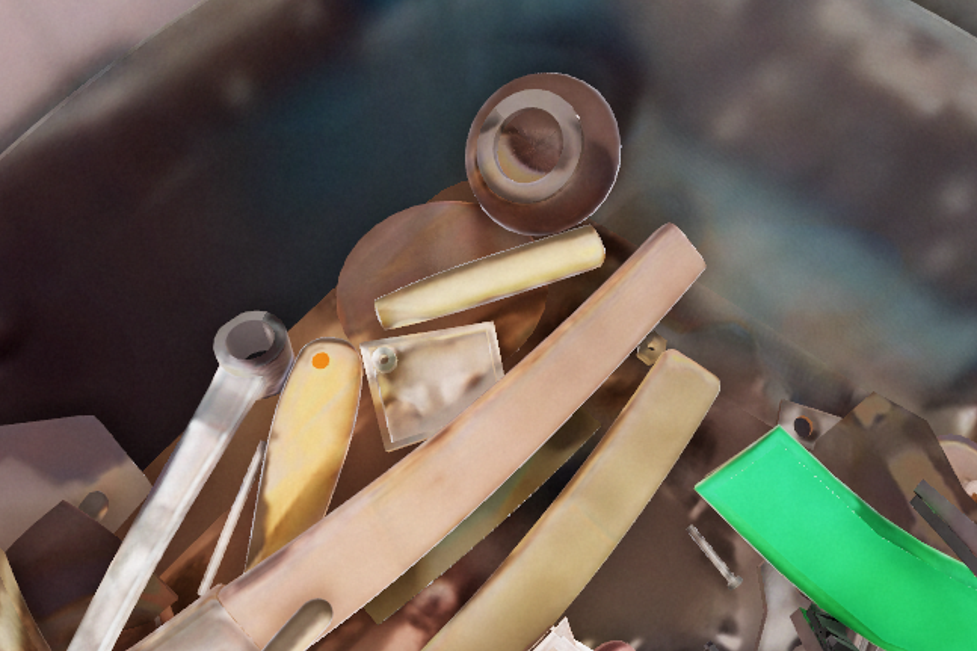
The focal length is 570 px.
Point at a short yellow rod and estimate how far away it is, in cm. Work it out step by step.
Pixel: (390, 311)
Edges: (377, 315), (602, 242)
Size in the image = sqrt((602 - 377)^2 + (315 - 242)^2) = 237 px
True size ≈ 9.1 cm
Depth = focal length * true size / size in the image = 570 * 9.1 / 237 = 21.9 cm
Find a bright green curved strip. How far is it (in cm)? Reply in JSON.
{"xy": [847, 573], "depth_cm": 10.4}
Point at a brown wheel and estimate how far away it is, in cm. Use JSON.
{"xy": [551, 186], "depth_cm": 21.6}
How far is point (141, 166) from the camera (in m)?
0.159
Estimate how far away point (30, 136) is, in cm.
12.6
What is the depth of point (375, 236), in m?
0.255
